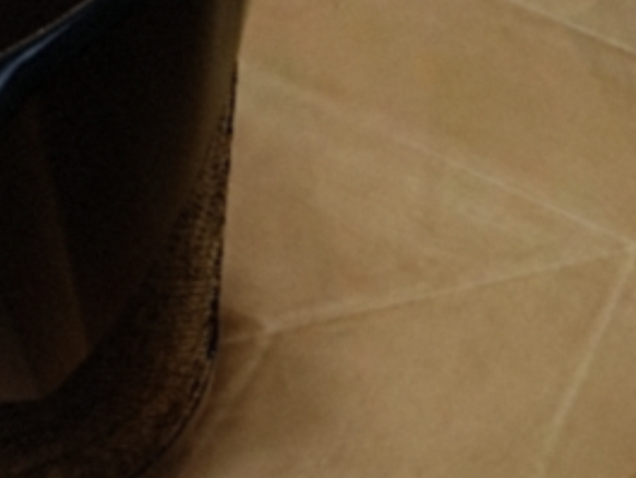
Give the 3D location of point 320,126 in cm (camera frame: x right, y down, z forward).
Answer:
(0.2, -6.1, 54.0)

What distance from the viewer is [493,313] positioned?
1.550 feet

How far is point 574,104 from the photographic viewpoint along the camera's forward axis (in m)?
0.564

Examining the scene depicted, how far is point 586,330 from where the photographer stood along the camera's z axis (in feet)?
1.541

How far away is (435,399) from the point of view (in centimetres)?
44.1

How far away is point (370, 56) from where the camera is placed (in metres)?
0.576

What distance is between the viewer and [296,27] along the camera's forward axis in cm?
58.6

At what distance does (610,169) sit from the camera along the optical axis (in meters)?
0.536

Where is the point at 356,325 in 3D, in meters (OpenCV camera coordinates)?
(0.019, 0.043, 0.463)

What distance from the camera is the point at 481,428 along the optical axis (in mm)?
433

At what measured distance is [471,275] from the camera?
1.594ft
